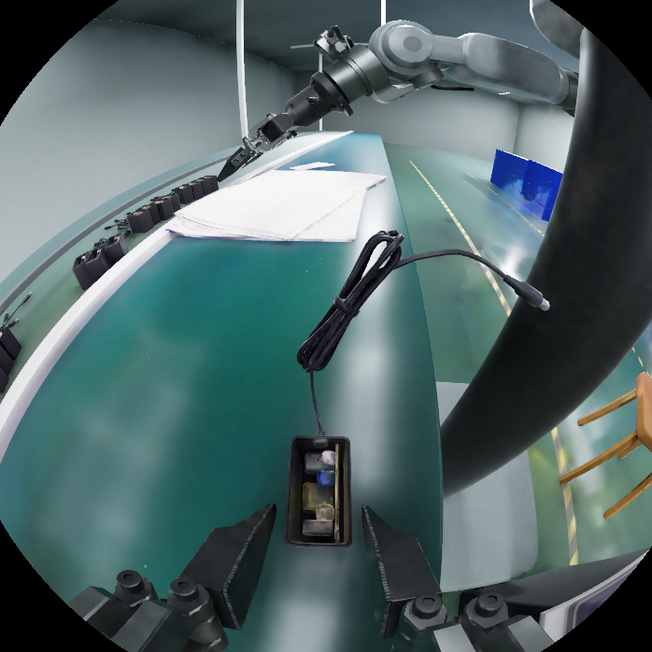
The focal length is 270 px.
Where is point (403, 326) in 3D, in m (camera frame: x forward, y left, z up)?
(0.218, -0.065, 0.000)

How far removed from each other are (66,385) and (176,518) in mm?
181

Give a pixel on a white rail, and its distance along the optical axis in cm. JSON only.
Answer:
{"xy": [56, 343], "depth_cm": 18.5}

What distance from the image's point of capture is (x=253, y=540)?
0.062 metres

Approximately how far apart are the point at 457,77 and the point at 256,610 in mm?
553

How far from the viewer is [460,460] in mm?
313

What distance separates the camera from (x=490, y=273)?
1612mm

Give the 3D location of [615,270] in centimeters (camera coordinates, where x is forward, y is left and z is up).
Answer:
(9.6, -18.4, 3.5)

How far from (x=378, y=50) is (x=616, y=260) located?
0.332 metres

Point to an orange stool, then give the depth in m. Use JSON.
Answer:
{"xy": [588, 418], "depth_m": 0.697}

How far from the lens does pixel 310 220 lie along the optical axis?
0.367 meters

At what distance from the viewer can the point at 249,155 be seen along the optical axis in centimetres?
27.2

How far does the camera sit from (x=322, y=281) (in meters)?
0.267

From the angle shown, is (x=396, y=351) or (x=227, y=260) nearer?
(x=396, y=351)

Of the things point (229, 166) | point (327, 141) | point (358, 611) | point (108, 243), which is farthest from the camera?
point (327, 141)

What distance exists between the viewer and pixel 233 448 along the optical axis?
0.144m

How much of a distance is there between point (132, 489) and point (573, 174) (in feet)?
1.197

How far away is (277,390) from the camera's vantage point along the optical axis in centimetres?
17.5

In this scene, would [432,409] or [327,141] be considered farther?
[327,141]
